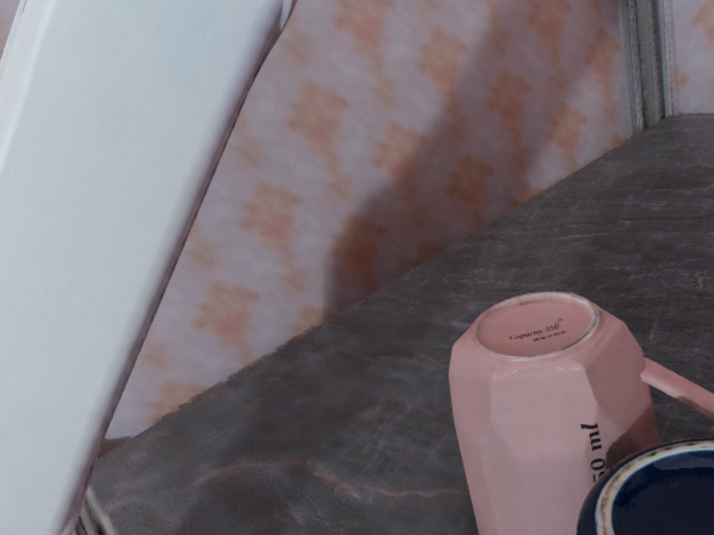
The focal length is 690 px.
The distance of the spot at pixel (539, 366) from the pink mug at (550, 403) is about 0.014 meters.
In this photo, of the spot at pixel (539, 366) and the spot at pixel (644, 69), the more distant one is the spot at pixel (644, 69).
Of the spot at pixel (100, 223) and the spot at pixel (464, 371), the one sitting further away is the spot at pixel (464, 371).
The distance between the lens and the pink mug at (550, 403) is 0.256 meters.
